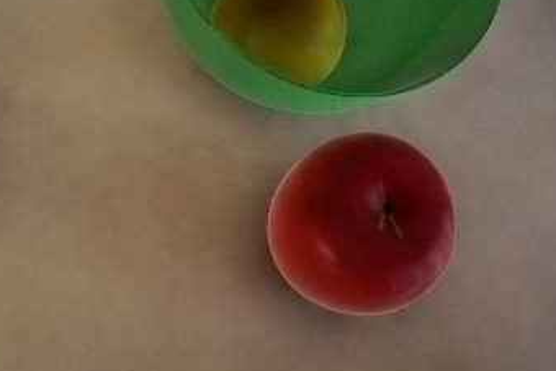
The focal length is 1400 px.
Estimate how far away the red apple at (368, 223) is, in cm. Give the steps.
Actual size: about 7.6 cm
Edges: (268, 223), (456, 223)
Size in pixels = 456 - 268 = 188 px
Depth = focal length * actual size / size in pixels = 1400 * 7.6 / 188 = 56.6 cm
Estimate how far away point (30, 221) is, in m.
0.599
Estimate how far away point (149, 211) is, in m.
0.612
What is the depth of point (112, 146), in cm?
62.0
